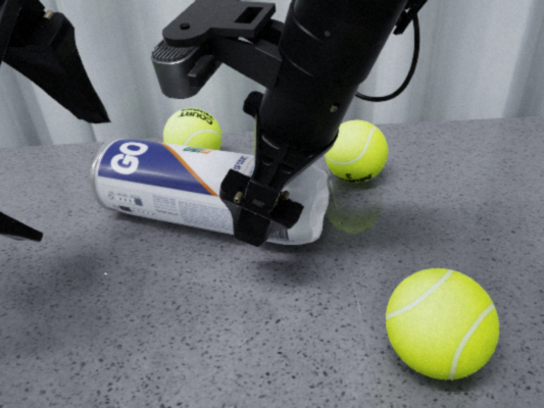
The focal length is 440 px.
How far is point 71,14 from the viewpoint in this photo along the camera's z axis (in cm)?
52.4

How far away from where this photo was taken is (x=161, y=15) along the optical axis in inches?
20.81

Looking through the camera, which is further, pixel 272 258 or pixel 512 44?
pixel 512 44

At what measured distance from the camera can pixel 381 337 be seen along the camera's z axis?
30.9 cm

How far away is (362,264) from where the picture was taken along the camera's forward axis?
373 mm

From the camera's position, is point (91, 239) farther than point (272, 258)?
Yes

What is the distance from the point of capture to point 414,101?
618mm

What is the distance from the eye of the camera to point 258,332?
0.320 meters

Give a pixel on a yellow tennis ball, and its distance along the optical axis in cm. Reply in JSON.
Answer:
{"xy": [431, 325], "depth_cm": 24.6}

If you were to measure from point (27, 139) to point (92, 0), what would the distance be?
0.214 m

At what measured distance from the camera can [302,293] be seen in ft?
1.146

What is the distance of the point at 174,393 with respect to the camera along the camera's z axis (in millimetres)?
283

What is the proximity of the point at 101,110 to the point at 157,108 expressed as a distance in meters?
0.301

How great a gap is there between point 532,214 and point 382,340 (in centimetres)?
22.5

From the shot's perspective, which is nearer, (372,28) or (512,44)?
(372,28)

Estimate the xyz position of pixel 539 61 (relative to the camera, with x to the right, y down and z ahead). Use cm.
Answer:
(36.7, -19.5, 59.3)

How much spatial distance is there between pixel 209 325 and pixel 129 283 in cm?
8.7

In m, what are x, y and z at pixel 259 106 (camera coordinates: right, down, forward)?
(-0.008, -0.069, 0.313)
